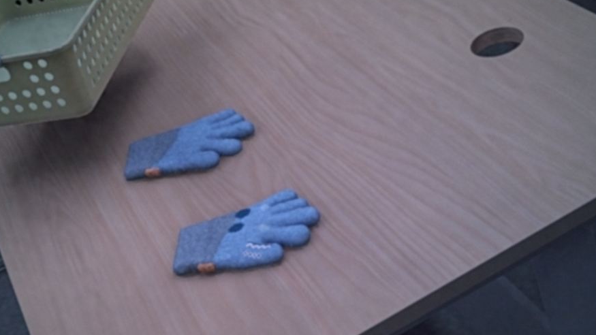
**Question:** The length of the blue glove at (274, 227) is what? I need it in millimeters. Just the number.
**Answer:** 133

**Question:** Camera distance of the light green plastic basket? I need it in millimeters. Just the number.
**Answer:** 1014

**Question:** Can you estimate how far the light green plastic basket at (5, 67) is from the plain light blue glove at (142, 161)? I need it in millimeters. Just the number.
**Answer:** 169

